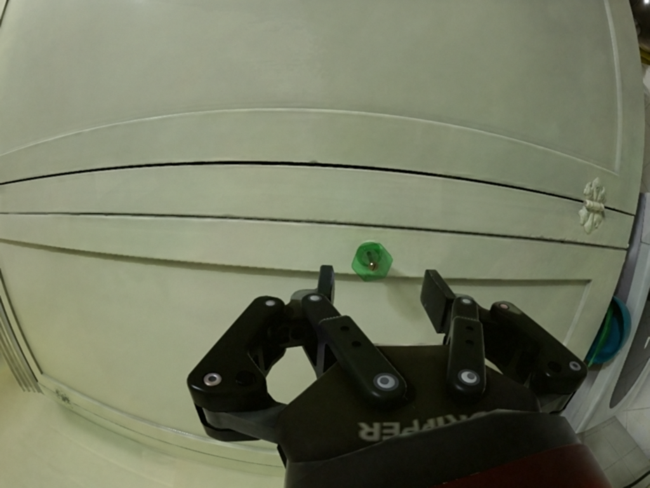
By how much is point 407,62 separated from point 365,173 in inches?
4.05

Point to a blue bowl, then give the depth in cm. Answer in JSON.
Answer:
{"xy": [617, 341], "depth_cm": 27.0}

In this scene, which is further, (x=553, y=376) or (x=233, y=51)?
(x=233, y=51)

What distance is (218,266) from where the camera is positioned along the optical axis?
0.828 feet

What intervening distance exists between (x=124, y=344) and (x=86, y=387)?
0.221 m

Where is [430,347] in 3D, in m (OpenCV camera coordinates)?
(0.038, 0.037, 0.093)

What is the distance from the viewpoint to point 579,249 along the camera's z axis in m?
0.232

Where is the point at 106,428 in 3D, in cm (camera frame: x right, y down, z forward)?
(-44.6, 37.7, 36.9)

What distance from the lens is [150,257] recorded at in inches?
9.61

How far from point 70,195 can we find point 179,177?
0.160 metres

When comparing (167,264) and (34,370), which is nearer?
(167,264)

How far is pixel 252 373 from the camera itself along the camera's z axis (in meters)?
0.075

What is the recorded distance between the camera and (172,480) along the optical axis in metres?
0.319

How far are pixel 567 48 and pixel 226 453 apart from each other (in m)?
0.713

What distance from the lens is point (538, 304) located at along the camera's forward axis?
10.27 inches

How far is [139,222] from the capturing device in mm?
233

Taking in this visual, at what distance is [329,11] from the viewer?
18.1 cm

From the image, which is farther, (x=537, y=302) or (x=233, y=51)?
(x=537, y=302)
